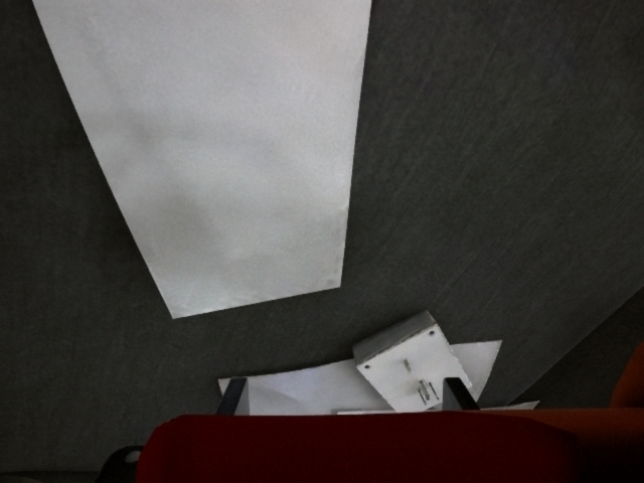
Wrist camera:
In this picture, how far from the camera is the white plug at (408,382)? A rough figure will do.
Answer:
around 37 cm
Pixel (47,268) — depth? A rough figure will do.
Answer:
around 26 cm
From where this photo was taken, how far away is pixel (168,368)? A rough figure will do.
Answer:
around 33 cm
Verify: pixel (46,338) has smaller depth from the camera than pixel (491,32).
Answer:
nope
Quick one: depth of pixel (364,217)? A rough figure will do.
Answer:
around 27 cm
Give the depth of pixel (280,316) relative to the camera. A rough figure will do.
Answer:
around 32 cm
Pixel (47,268) from the white plug at (408,382), distance? A rough figure will do.
Answer:
around 31 cm
